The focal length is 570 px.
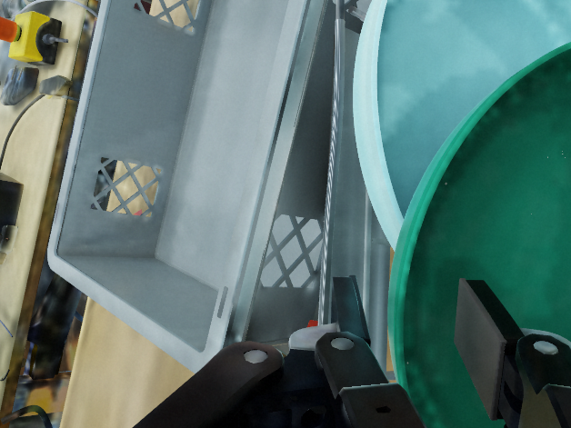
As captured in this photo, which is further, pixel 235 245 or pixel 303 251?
pixel 303 251

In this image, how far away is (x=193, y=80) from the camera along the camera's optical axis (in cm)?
63.9

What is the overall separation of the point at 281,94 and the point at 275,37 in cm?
21.1

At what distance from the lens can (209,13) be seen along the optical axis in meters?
0.634

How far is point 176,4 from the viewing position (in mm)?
607

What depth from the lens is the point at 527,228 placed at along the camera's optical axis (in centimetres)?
21.0

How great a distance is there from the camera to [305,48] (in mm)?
385

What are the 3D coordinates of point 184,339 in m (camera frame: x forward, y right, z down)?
(0.420, -0.075, 0.092)

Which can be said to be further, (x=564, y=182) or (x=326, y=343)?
(x=564, y=182)

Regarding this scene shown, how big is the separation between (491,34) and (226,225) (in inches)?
14.29

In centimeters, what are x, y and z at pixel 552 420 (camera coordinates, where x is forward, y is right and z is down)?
(9.6, 4.5, 3.5)

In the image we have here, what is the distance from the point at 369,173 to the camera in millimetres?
200

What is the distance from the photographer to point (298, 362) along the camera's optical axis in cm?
12.6

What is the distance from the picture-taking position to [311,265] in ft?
1.489

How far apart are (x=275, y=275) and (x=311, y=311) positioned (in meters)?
0.065

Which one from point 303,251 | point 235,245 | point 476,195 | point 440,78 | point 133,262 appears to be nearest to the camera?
point 476,195

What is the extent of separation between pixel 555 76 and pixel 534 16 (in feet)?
0.309

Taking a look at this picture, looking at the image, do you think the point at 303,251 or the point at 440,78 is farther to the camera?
the point at 303,251

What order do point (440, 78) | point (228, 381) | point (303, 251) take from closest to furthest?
point (228, 381) < point (440, 78) < point (303, 251)

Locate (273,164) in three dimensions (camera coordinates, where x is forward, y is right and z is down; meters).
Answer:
(0.394, -0.009, -0.035)

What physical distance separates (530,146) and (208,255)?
0.426 metres

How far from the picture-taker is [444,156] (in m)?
0.174
